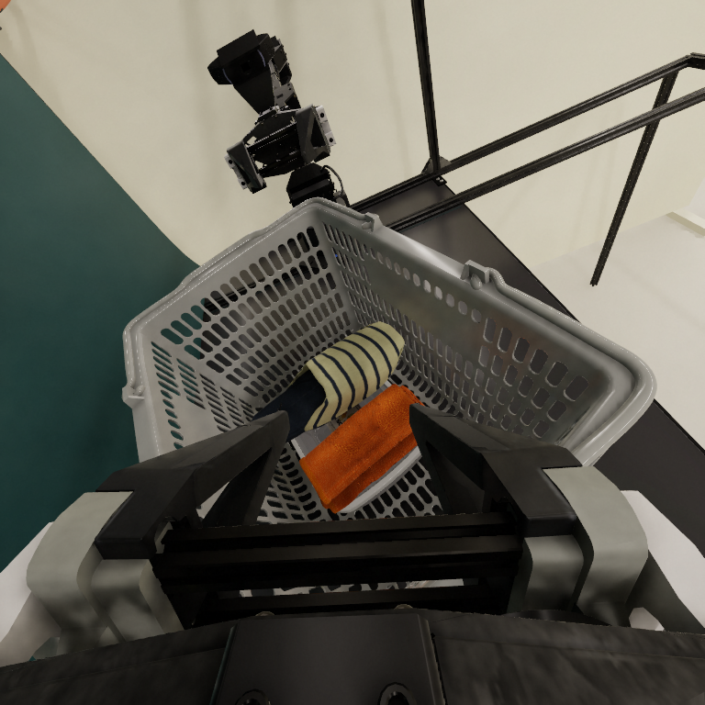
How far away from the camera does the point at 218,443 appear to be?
10.9cm

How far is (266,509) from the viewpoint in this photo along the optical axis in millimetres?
358

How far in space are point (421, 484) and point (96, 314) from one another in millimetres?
594

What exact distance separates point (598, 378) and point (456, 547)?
0.641 feet

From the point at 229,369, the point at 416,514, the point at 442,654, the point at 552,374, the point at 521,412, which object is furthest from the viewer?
the point at 229,369

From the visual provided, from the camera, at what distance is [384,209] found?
85.3 centimetres

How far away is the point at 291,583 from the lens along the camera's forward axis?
74mm

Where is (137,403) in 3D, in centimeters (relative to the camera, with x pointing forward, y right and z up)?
(32.6, -22.3, -5.3)

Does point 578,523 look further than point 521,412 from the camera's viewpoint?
No

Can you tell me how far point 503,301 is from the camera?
255 mm

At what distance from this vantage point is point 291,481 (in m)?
0.49

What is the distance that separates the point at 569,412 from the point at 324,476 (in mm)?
248

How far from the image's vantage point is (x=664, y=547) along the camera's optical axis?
0.218 feet

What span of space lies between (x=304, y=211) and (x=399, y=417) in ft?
1.05

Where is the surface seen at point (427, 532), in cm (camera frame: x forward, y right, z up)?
(7.8, 1.8, -4.5)

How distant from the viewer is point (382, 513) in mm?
413
